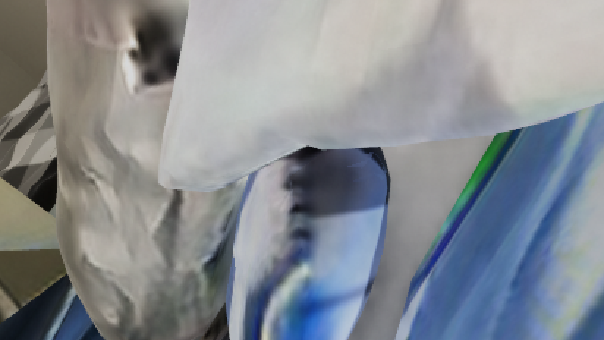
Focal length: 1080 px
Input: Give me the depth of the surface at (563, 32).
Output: Approximately 32.7 cm.
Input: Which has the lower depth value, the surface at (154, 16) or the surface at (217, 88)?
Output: The surface at (217, 88) is the nearer one.
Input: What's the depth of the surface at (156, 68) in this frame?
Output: 64.5 cm, roughly.
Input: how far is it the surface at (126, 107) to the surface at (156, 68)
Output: Estimated: 3.9 cm.
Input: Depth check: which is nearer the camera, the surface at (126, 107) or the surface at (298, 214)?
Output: The closer one is the surface at (298, 214).
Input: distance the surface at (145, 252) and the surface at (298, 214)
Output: ~17.2 cm
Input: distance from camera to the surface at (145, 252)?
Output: I'd say 71.5 cm.
